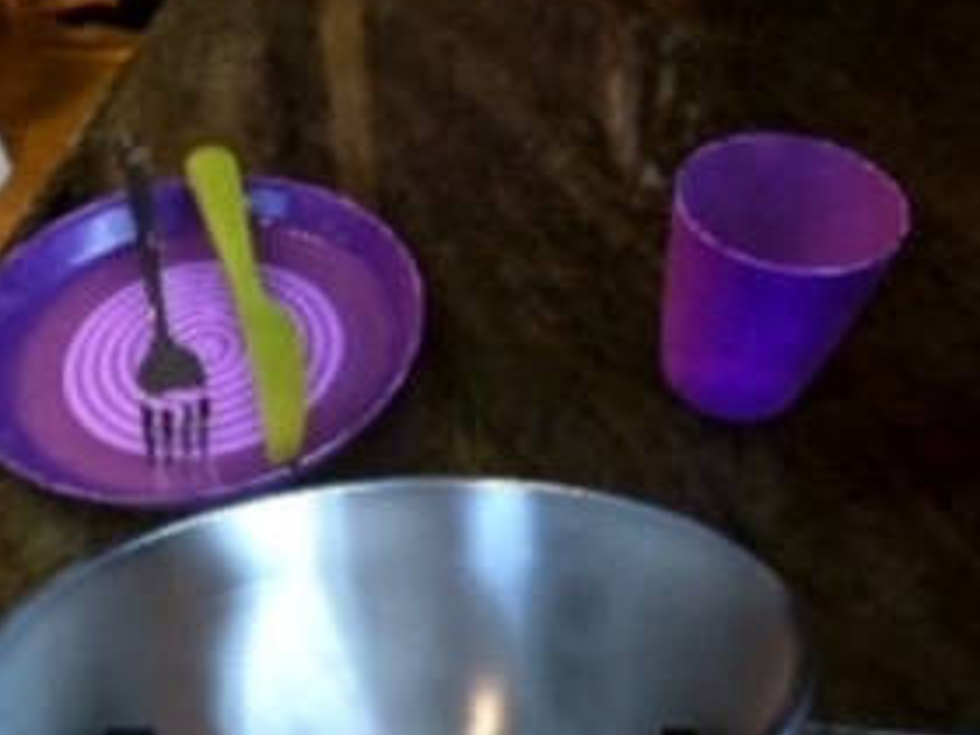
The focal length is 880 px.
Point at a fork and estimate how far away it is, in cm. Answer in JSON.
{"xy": [155, 369], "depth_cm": 35.7}
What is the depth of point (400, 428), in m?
0.35
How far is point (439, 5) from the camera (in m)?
0.56
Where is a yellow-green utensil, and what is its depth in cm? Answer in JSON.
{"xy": [264, 330], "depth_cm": 36.0}
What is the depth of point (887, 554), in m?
0.31
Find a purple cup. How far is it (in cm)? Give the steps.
Location: (824, 225)
Edges: (672, 216), (847, 325)
Size in pixels = √((847 − 672)² + (325 − 216)²) = 206 px
True size ≈ 7.0 cm
Distance from the camera = focal length × true size ÷ size in pixels = 880 × 7.0 ÷ 206 = 29.9 cm
